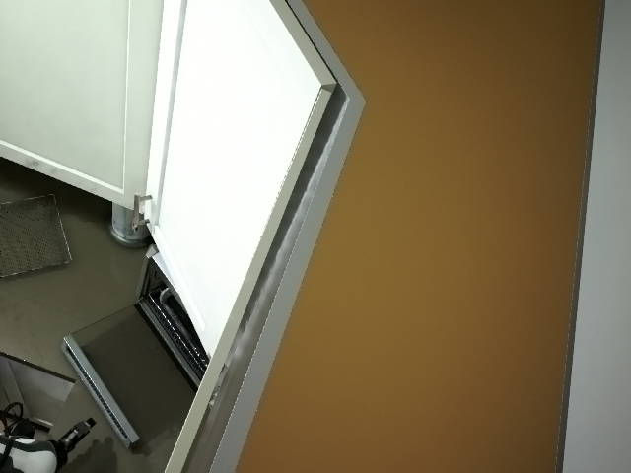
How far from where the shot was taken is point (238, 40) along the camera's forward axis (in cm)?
88.9

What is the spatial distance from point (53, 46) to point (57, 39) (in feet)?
0.080

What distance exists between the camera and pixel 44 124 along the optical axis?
1.457 metres

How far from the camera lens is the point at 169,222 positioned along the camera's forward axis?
4.815 feet

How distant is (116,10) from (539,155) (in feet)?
2.432

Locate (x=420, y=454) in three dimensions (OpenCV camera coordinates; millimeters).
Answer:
(87, 180, 559)

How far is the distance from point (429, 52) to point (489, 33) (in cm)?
10.1

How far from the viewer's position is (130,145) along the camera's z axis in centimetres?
141.2

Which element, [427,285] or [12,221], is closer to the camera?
[427,285]

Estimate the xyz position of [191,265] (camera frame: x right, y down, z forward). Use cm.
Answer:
(-25.9, 6.1, 141.7)

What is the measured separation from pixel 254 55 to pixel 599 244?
1.541ft

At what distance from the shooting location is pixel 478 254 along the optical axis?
674mm

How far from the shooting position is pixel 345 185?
0.672 m

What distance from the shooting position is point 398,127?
0.728 metres

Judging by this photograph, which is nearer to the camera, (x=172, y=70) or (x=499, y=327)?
(x=499, y=327)

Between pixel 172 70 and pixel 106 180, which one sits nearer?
pixel 172 70

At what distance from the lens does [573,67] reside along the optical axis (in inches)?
33.64
